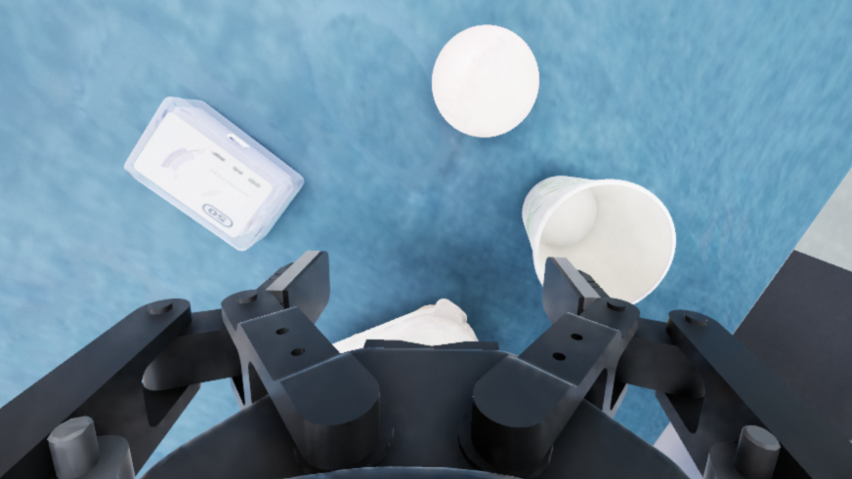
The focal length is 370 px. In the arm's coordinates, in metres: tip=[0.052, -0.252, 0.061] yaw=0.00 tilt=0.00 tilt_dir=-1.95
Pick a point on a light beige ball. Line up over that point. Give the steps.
Light beige ball: at (499, 85)
Where the gripper would land: (442, 205)
Gap right in the picture ~ 0.029 m
Gap up in the picture ~ 0.079 m
Picture right, in the arm's axes = (cos(yaw), sin(yaw)) = (cos(0.00), sin(0.00)) = (1.000, 0.000)
Picture up, in the arm's axes = (-sin(yaw), cos(yaw)) = (0.000, 1.000)
Move = gap right * picture right + gap up * picture up = 0.029 * (1.000, 0.000) + 0.079 * (0.000, 1.000) = (0.029, 0.079) m
New position = tip + move = (0.052, -0.252) + (0.029, 0.079) = (0.081, -0.173) m
Distance to move = sqrt(0.029**2 + 0.079**2) = 0.084 m
Lined up before the move (within 0.02 m)? 0.084 >= 0.02, so no
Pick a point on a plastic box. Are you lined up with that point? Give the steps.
Plastic box: at (193, 141)
Where the gripper would land: (442, 205)
Gap right in the picture ~ -0.150 m
Gap up in the picture ~ 0.043 m
Picture right, in the arm's axes = (cos(yaw), sin(yaw)) = (cos(0.00), sin(0.00)) = (1.000, 0.000)
Picture up, in the arm's axes = (-sin(yaw), cos(yaw)) = (0.000, 1.000)
Move = gap right * picture right + gap up * picture up = -0.150 * (1.000, 0.000) + 0.043 * (0.000, 1.000) = (-0.150, 0.043) m
New position = tip + move = (0.052, -0.252) + (-0.150, 0.043) = (-0.098, -0.209) m
Distance to move = sqrt((-0.150)**2 + 0.043**2) = 0.156 m
Lined up (within 0.02 m)? 0.156 >= 0.02, so no
